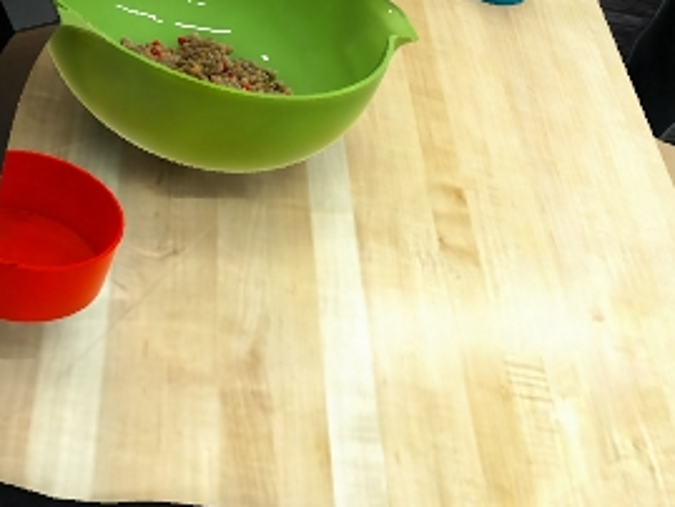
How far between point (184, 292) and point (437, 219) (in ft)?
0.590

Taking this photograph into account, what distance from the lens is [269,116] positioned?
22.11 inches

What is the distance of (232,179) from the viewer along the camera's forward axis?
644mm

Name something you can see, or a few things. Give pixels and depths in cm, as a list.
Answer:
- red measuring cup [48, 237]: 51.9 cm
- green bowl [347, 28]: 68.2 cm

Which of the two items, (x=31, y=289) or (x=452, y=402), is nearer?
(x=31, y=289)

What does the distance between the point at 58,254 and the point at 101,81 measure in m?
0.100

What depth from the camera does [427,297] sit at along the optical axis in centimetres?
62.2

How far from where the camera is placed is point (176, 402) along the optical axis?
1.701ft

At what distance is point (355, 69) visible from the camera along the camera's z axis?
673mm

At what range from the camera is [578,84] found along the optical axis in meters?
0.856

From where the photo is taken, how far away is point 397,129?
2.402 ft

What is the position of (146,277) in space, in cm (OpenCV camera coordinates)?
(-9.4, 1.3, 57.0)

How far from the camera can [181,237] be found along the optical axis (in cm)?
59.8

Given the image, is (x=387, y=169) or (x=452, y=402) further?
(x=387, y=169)

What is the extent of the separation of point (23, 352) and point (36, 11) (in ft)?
0.579

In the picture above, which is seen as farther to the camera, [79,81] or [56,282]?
[79,81]

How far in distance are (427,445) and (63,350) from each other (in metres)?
0.178

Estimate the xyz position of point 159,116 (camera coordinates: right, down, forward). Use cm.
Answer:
(-8.6, -6.7, 56.2)
